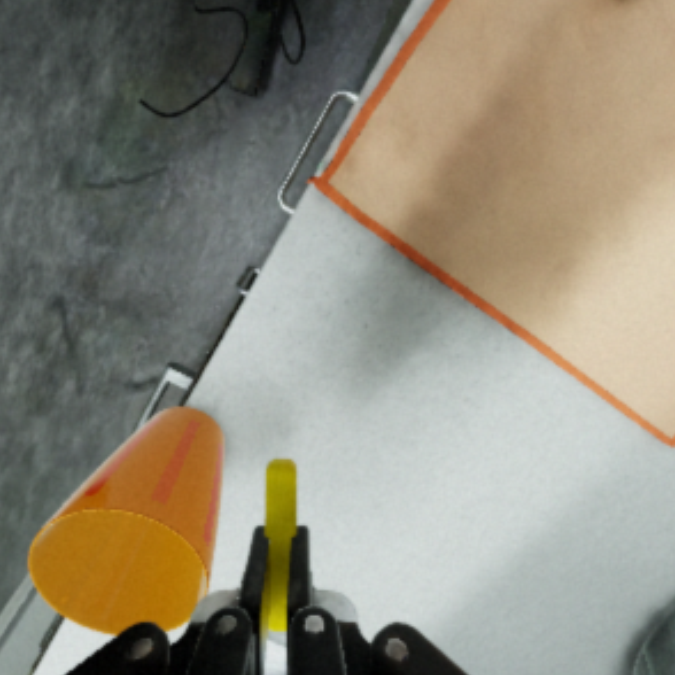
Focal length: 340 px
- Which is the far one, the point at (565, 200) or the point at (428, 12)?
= point at (565, 200)
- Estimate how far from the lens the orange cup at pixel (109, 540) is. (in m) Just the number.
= 0.200
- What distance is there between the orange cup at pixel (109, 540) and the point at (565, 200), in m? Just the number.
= 0.301
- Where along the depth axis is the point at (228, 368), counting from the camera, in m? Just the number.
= 0.210
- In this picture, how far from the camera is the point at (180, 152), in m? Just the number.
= 0.854
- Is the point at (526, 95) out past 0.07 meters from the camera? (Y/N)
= Y.
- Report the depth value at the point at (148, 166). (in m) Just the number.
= 0.864
